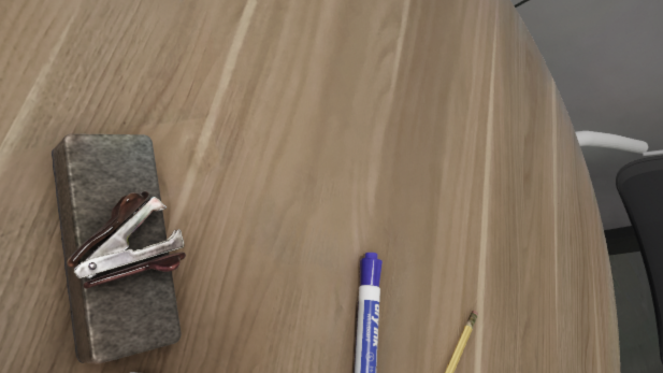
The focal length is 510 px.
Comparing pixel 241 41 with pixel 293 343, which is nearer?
pixel 293 343

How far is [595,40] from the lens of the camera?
45.88 inches

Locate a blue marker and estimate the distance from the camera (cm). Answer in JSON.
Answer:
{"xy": [369, 336], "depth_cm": 40.8}

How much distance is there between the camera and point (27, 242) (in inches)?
11.16

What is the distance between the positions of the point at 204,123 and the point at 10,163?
0.423 feet

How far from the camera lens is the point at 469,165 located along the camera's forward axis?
1.944ft

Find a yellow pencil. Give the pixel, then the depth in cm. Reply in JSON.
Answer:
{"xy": [459, 347], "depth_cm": 49.4}

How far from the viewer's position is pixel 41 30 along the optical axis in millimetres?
315

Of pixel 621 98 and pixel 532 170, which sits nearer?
pixel 532 170

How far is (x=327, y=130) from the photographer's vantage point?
45.6cm

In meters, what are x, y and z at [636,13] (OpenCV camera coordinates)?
(0.648, -0.367, 1.085)

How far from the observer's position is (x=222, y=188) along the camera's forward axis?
0.37 m

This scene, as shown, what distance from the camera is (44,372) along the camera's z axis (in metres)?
0.27

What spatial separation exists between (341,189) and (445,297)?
0.528 ft

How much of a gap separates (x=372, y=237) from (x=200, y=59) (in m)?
0.21

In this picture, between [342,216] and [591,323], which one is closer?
[342,216]

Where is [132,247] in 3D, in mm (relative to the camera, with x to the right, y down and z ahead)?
(-114, 35, 292)

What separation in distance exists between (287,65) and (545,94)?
49.4cm

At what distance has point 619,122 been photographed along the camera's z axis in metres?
1.36
